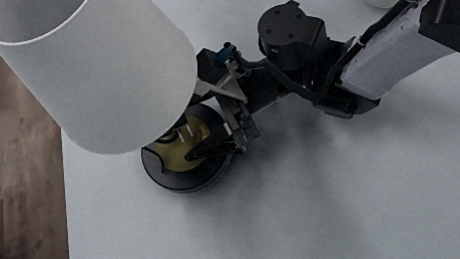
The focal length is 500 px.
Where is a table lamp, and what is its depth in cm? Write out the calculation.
Location: (33, 14)
Opposite edges: (55, 120), (164, 14)
Size in pixels = √((164 − 55)² + (120 − 14)²) = 152 px
True size ≈ 14.2 cm
Distance = focal length × true size ÷ size in pixels = 500 × 14.2 ÷ 152 = 46.7 cm
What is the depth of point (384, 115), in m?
0.643
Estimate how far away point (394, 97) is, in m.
0.650
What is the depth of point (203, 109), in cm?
70.9
